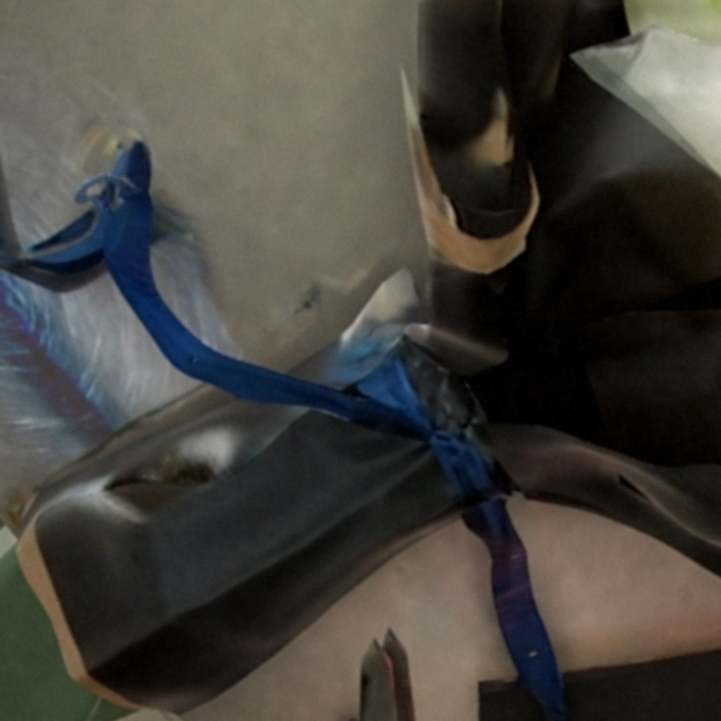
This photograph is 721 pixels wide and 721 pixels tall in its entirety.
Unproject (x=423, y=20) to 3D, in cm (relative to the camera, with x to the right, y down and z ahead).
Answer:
(1.2, -6.4, 13.4)

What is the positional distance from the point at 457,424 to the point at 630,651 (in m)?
0.16

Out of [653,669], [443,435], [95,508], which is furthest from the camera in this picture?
[653,669]

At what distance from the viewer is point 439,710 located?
309mm

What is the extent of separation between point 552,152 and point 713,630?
243 mm

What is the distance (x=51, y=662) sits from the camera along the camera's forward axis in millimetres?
530

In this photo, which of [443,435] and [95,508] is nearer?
[443,435]

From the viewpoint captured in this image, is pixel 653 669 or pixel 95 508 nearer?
pixel 95 508

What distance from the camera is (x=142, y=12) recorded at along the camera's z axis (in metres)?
0.25

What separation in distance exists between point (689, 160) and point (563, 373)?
0.07m

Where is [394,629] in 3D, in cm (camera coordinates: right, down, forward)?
(1.4, 11.1, 30.1)

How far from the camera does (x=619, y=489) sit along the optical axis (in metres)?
0.21

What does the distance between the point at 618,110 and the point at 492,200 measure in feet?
0.12

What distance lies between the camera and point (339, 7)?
252mm

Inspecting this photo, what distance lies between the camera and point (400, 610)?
11.76 inches

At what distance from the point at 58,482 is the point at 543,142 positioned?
220 millimetres

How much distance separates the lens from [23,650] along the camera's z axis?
0.51 metres

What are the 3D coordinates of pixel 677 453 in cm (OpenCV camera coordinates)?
(8.0, 2.3, 18.0)

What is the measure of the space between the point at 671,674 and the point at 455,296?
23.7cm

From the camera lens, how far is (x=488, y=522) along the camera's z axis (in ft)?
0.74

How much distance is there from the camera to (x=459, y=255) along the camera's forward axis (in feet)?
0.43

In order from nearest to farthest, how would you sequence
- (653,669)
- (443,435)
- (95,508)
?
(443,435) → (95,508) → (653,669)
